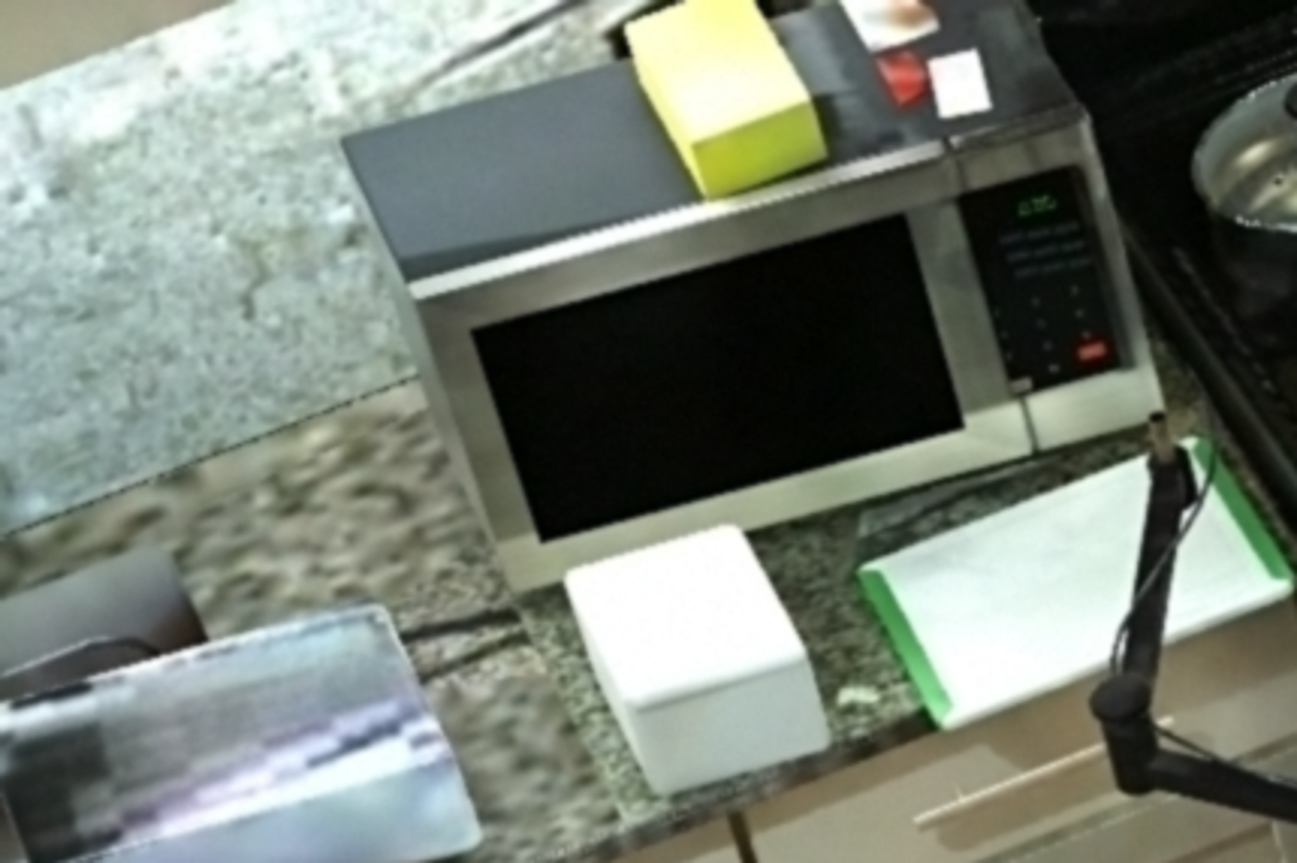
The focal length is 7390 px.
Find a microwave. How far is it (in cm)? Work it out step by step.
Location: (631, 312)
Endpoints: (416, 368), (1106, 180)
Size in the image = sqrt((1106 - 416)**2 + (368 - 180)**2) = 715 px
Physical size ~ 50.9 cm
Depth = focal length * physical size / size in the image = 7390 * 50.9 / 715 = 526.1 cm
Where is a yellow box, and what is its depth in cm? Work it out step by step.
Location: (746, 82)
Endpoints: (664, 122), (788, 60)
Size in the image = sqrt((788 - 664)**2 + (122 - 60)**2) = 139 px
Physical size ~ 10.3 cm
Depth = focal length * physical size / size in the image = 7390 * 10.3 / 139 = 547.6 cm
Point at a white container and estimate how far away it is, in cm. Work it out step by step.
Location: (653, 644)
Endpoints: (660, 543), (737, 775)
Size in the image = sqrt((737 - 660)**2 + (775 - 543)**2) = 244 px
Physical size ~ 18.1 cm
Depth = focal length * physical size / size in the image = 7390 * 18.1 / 244 = 548.2 cm
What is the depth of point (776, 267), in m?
5.262
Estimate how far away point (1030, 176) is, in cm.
525.0
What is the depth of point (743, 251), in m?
5.251
